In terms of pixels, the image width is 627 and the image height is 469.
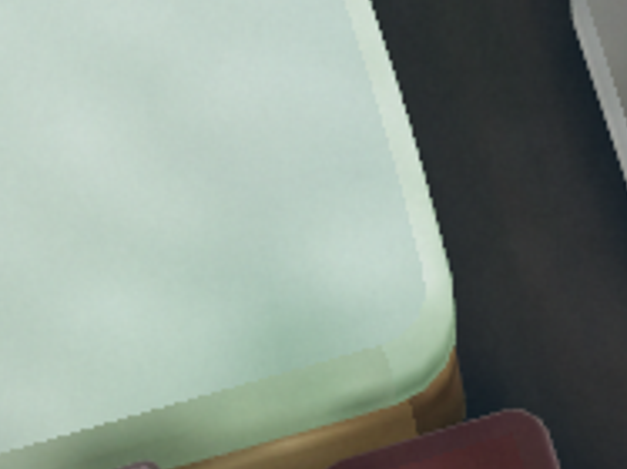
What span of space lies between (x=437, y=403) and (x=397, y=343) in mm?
20

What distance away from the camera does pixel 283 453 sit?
22.97 inches

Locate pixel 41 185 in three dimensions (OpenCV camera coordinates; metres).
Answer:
(-0.031, -0.006, 0.573)

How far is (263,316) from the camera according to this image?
56.6cm

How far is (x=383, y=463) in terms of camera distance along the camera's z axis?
57.8cm

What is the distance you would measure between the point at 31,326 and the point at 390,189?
0.044 metres

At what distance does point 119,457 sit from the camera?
0.567 m

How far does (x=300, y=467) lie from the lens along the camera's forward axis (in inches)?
23.24

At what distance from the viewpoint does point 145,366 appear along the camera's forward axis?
0.566m

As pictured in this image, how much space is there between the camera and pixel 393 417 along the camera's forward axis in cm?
58.0

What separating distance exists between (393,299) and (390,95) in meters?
0.025

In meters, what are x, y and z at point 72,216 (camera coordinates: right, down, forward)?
(-0.028, -0.002, 0.572)

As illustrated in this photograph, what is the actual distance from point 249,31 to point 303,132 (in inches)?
0.55

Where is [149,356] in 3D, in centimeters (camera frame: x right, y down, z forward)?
(-1.9, 1.4, 56.6)

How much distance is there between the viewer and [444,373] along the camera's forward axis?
1.893 feet

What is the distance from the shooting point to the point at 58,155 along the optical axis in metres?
0.574
